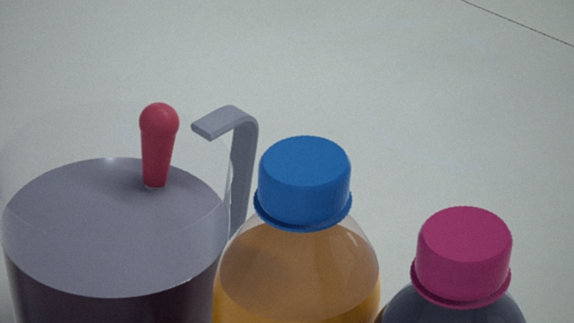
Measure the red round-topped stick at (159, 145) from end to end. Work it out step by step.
Physical span ≈ 3.8 cm
Edge pixels: (159, 102), (159, 189)
Apparent span = 189 - 102 = 87 px
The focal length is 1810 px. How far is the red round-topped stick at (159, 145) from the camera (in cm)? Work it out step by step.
Distance = focal length * physical span / apparent span = 1810 * 3.8 / 87 = 79.1 cm
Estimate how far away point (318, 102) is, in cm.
94.3
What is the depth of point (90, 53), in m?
0.97
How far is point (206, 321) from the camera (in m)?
0.74
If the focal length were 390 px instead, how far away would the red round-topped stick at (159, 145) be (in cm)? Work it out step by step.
Distance = focal length * physical span / apparent span = 390 * 3.8 / 87 = 17.0 cm
